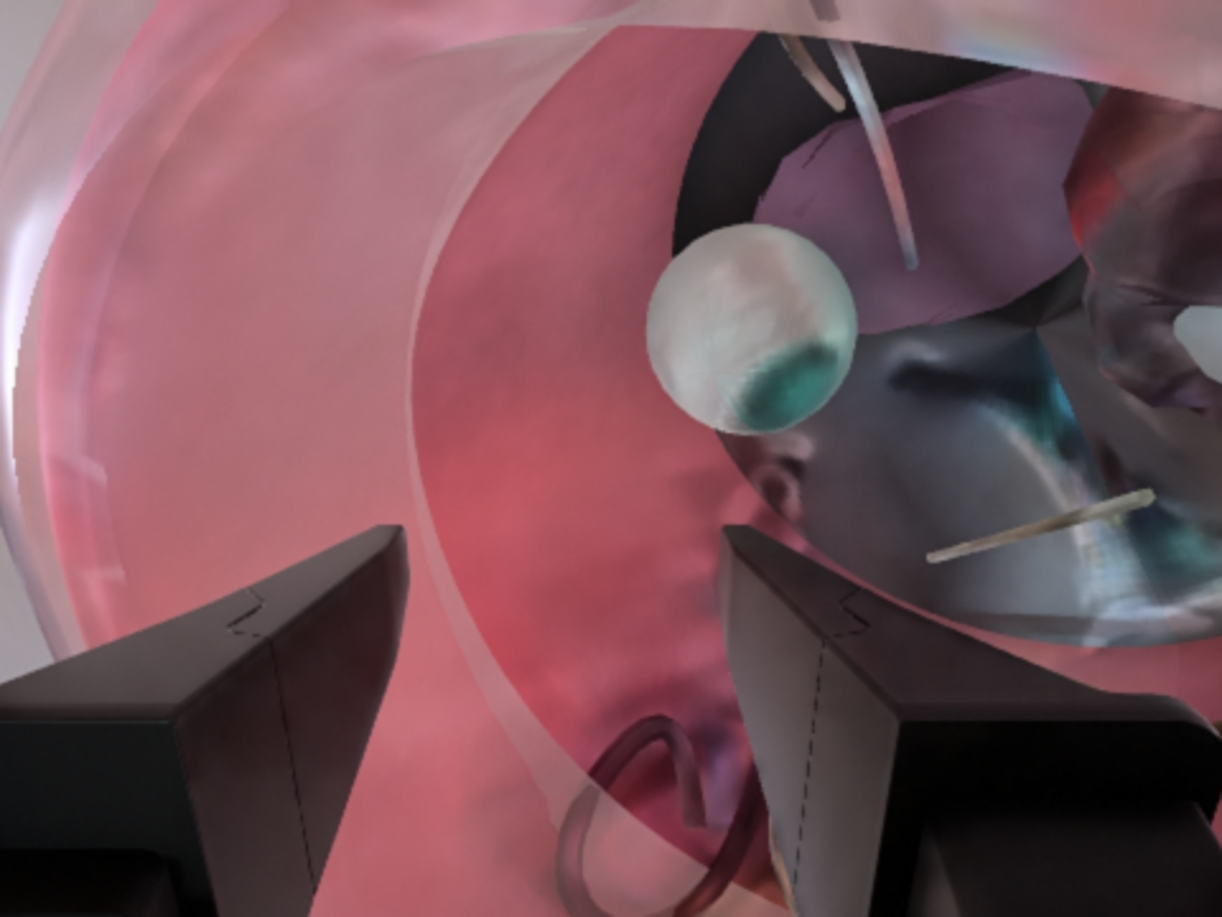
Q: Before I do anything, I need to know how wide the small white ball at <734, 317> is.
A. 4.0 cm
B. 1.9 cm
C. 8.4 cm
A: A. 4.0 cm
